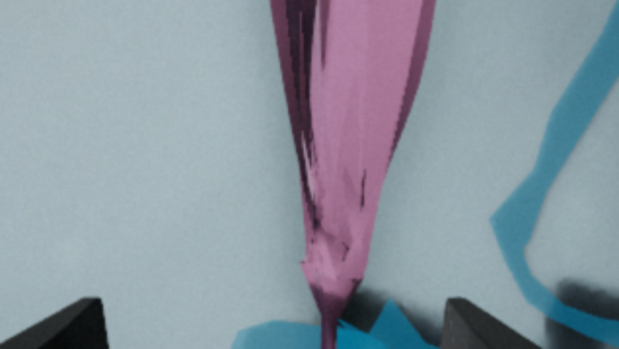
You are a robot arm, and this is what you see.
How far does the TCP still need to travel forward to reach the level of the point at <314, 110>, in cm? 6.3 cm more.
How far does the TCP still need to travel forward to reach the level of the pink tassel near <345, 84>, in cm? 5.6 cm more.
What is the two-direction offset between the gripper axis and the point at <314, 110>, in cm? It's 0.7 cm right and 1.2 cm up in the gripper's frame.
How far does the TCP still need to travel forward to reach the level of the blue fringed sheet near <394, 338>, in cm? 5.8 cm more.
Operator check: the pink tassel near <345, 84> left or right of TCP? I'm going with right.
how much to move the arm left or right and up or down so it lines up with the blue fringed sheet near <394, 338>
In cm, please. 2.8 cm right and 4.7 cm down, roughly.
